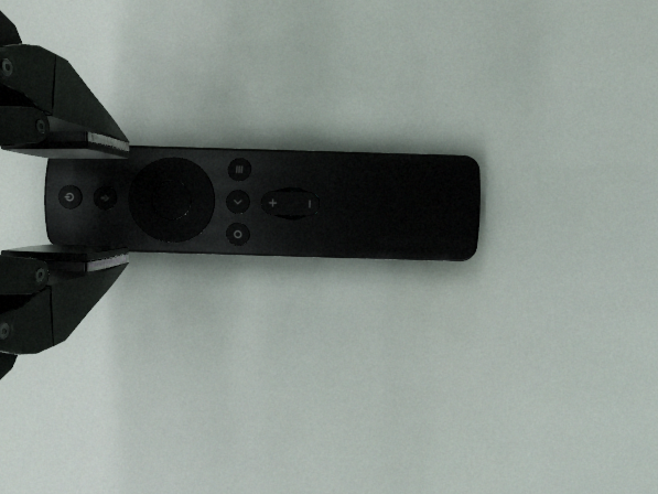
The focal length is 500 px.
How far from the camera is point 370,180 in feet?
0.55

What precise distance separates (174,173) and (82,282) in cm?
5.0

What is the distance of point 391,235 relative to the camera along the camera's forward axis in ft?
0.56

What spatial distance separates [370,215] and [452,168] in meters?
0.03

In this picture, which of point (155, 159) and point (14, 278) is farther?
point (155, 159)

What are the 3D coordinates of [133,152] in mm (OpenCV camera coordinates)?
(-66, -32, 171)

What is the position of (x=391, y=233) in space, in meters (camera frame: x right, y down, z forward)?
(0.021, -0.005, 0.170)

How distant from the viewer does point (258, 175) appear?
16.9 cm

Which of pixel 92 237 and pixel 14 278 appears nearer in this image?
pixel 14 278

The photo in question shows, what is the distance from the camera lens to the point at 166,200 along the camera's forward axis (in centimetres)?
16.9

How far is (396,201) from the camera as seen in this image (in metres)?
0.17

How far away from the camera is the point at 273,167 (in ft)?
0.56

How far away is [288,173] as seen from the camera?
169mm

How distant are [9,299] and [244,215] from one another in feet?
0.24

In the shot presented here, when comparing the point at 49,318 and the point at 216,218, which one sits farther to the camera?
the point at 216,218

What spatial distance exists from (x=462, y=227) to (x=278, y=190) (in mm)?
65

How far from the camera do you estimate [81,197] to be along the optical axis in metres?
0.17
